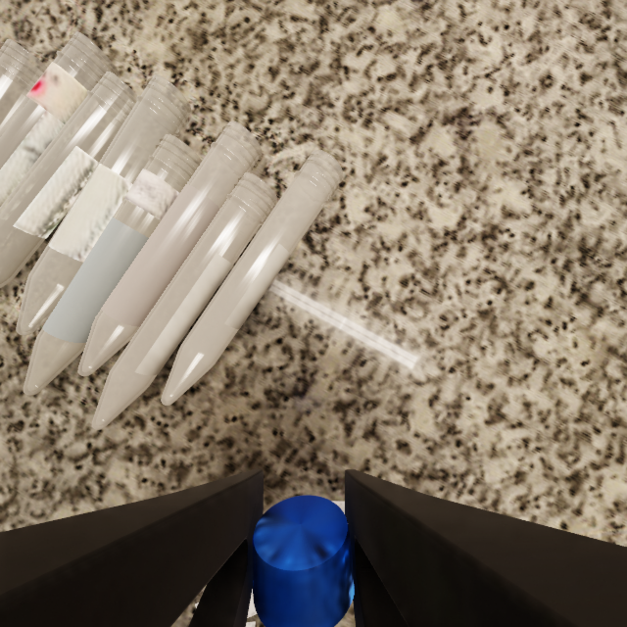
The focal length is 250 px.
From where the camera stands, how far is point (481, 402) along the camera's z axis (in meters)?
0.110

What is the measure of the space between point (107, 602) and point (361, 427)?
103 mm

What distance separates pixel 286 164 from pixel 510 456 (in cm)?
16.2

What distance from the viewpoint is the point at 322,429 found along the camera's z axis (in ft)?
0.360

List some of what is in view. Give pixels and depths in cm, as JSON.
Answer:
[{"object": "blue cap", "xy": [285, 535], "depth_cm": 5.0}, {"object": "translucent plastic tube", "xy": [122, 384], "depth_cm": 9.6}]

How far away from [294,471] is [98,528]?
3.97 inches

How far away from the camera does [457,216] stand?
0.115 meters

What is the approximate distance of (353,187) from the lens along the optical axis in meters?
0.116

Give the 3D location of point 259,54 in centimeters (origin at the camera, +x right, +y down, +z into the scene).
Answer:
(-2.6, -12.3, 12.1)

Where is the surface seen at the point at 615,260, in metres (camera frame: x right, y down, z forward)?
(0.135, -0.024, 0.114)

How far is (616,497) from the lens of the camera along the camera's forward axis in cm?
10.8

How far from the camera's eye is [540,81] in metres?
0.119

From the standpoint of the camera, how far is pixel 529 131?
0.118 metres

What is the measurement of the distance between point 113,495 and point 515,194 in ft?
0.725

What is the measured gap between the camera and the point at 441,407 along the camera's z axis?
0.110 m
